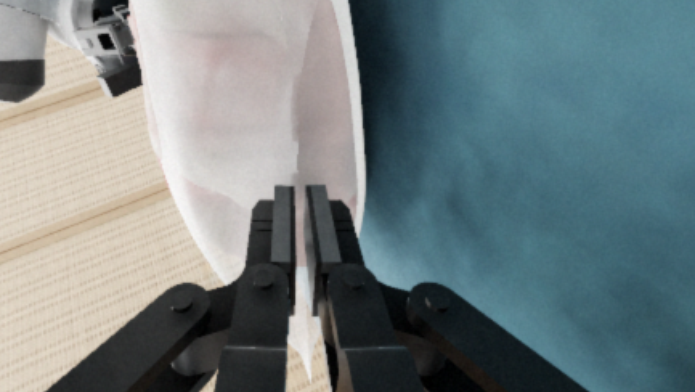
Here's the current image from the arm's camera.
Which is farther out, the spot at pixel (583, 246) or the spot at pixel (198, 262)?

The spot at pixel (198, 262).

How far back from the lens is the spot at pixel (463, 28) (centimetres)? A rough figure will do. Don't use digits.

Ten centimetres.

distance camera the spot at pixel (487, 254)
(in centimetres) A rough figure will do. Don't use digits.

Thirteen centimetres.

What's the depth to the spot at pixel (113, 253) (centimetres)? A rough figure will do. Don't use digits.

Ninety-five centimetres.

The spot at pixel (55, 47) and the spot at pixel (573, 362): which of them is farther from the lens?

The spot at pixel (55, 47).

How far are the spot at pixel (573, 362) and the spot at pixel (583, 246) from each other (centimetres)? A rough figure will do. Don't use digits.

Four centimetres.

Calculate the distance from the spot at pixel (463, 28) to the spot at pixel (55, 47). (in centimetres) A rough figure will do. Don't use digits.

One hundred forty-seven centimetres.

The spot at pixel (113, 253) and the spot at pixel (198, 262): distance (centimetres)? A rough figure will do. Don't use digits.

Twenty-five centimetres.

